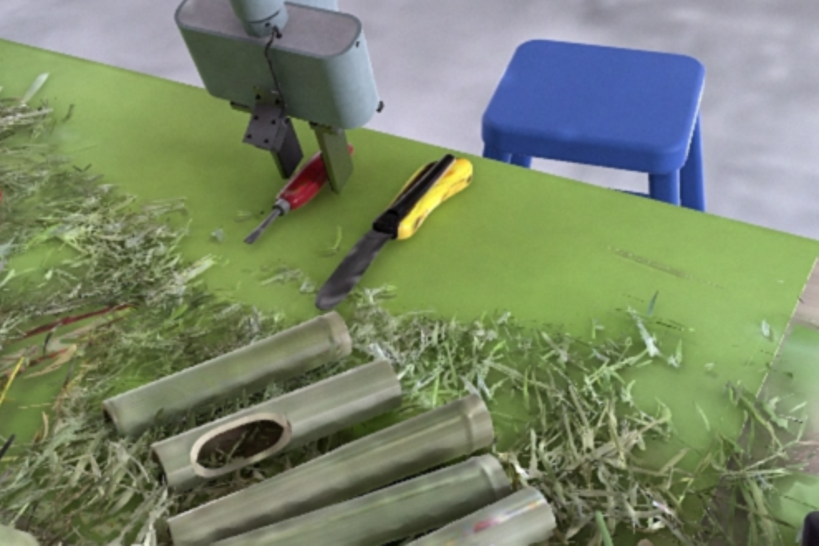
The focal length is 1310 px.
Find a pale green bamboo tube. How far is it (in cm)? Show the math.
Location: (375, 382)
Edge pixels: (267, 400), (286, 451)
Size in the image = sqrt((286 - 267)^2 + (451 - 400)^2) = 54 px
Actual size: about 3.5 cm
Distance from the camera = focal length * actual size / size in the image = 1310 * 3.5 / 54 = 84.9 cm
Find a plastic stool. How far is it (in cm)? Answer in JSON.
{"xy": [576, 107], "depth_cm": 182.0}
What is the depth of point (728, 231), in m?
1.044
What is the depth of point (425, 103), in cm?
278.5
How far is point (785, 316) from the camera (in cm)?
95.2
